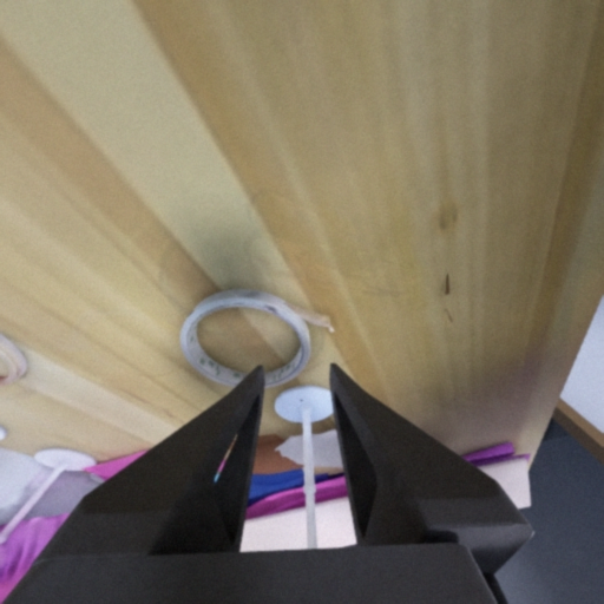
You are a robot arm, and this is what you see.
What depth does the camera see pixel (35, 136) at?
a. 122 millimetres b. 82 millimetres
b

how far between the white tape roll located at (293, 320) and pixel (35, 136)
a. 340 millimetres b. 142 millimetres c. 220 millimetres d. 92 millimetres
b

Please report the distance between the lens and the white tape roll located at (293, 320).
a. 219 millimetres b. 126 millimetres
b

